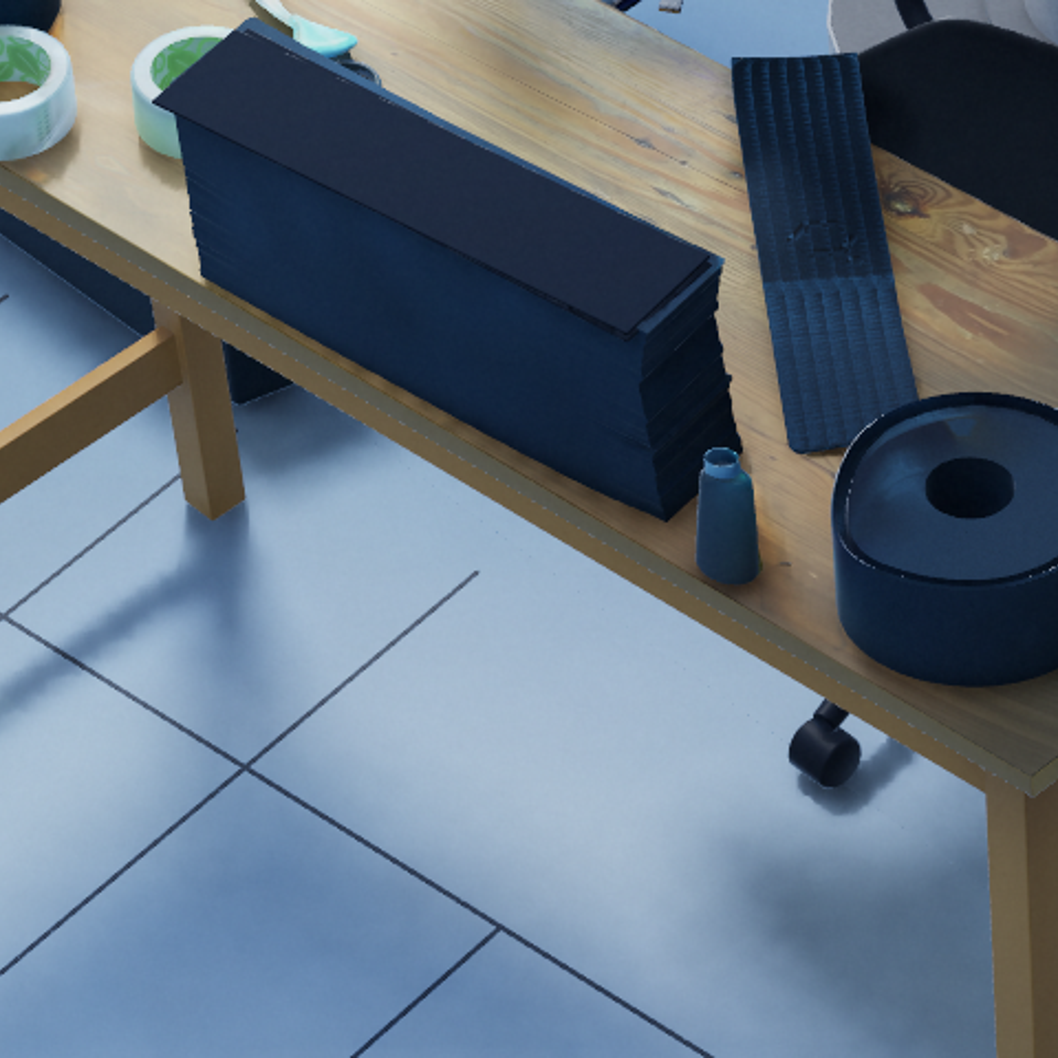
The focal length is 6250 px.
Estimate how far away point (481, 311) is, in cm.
433.2
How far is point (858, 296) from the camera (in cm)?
449.2
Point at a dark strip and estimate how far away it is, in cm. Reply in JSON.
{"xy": [854, 351], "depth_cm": 444.8}
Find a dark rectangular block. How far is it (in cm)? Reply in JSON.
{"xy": [437, 162], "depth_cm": 434.7}
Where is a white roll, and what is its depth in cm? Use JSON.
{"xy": [36, 47], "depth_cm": 469.7}
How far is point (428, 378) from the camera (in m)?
4.431
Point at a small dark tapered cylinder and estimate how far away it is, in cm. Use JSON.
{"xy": [730, 532], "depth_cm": 426.0}
